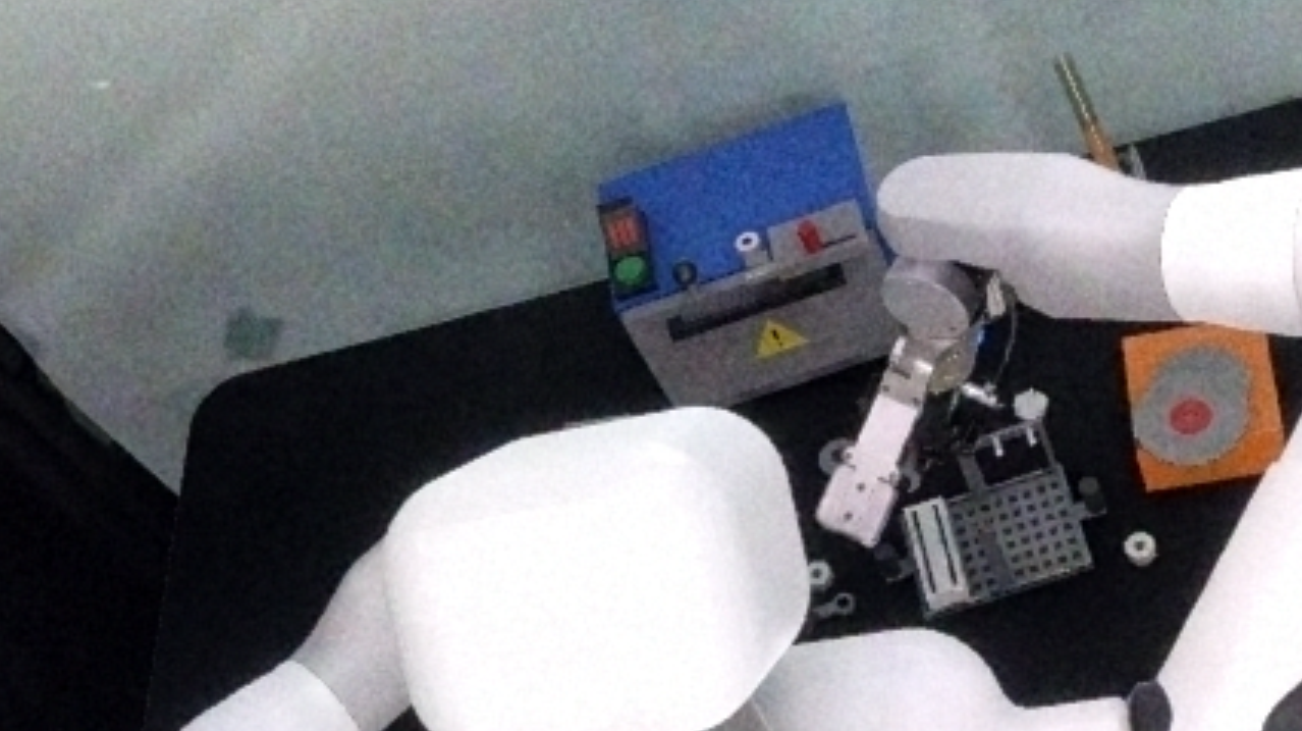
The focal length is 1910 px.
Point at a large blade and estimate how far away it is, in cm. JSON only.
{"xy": [1153, 408], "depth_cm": 151.1}
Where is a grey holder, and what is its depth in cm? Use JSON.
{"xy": [945, 536], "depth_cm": 154.0}
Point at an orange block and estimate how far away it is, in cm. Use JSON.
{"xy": [1150, 353], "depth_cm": 155.0}
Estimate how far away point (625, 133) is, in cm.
170.4
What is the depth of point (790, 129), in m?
1.652
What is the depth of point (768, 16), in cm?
161.7
